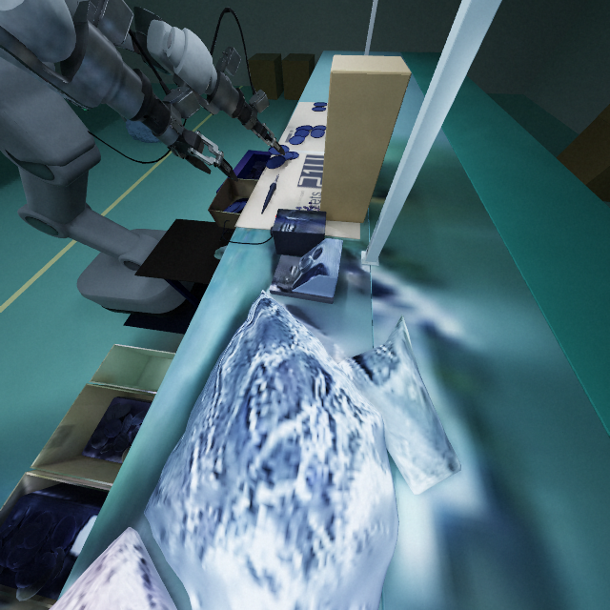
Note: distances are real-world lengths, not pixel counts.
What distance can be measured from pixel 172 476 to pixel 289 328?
0.253 metres

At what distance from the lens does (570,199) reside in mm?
601

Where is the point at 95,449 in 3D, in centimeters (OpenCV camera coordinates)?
(-92.1, 63.6, 79.5)

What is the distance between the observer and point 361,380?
326mm

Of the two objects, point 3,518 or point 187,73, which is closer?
point 187,73

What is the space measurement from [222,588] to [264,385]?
198 millimetres

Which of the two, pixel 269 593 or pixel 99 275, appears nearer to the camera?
pixel 269 593

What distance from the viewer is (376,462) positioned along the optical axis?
243mm

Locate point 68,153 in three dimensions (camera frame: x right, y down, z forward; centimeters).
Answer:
(-78.0, -49.7, 59.4)

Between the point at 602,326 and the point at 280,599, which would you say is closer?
the point at 280,599

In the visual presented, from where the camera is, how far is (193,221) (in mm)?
1003

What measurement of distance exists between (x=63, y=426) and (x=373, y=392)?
1.237 metres

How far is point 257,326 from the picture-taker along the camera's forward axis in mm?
327

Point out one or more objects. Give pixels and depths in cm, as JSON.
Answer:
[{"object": "open carton", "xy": [116, 363], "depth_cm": 90.1}, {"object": "brown upright cardboard box", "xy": [359, 134], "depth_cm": 37.2}, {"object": "blue-grey stand", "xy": [292, 282], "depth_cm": 42.2}, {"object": "dark soldering station", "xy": [294, 223], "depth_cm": 43.3}]

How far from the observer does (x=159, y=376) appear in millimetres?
1035

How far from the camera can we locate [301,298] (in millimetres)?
419

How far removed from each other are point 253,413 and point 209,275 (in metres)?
0.727

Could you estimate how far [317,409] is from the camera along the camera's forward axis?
26.4 centimetres
